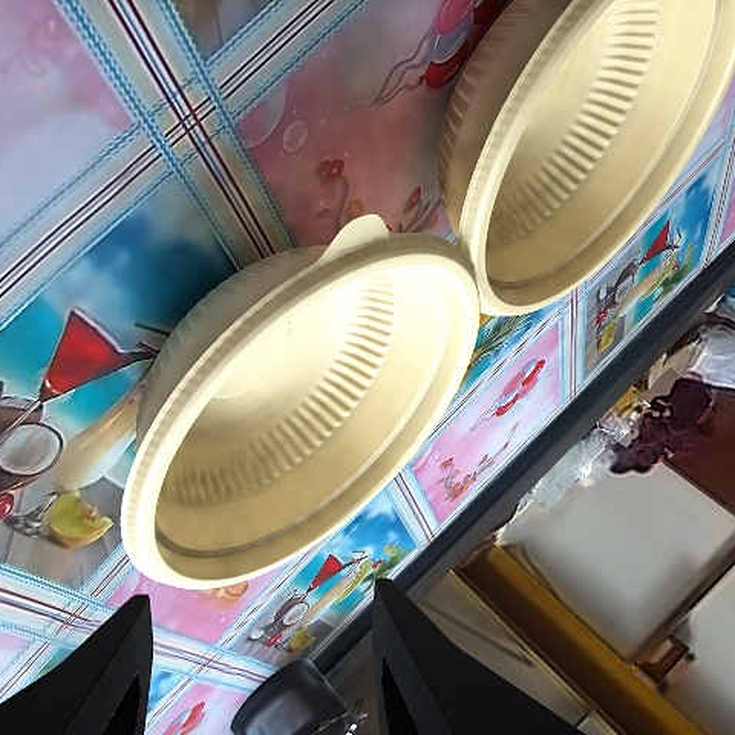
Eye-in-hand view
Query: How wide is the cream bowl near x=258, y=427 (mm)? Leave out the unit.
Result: 138
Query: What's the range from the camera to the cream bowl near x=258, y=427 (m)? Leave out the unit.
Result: 0.336
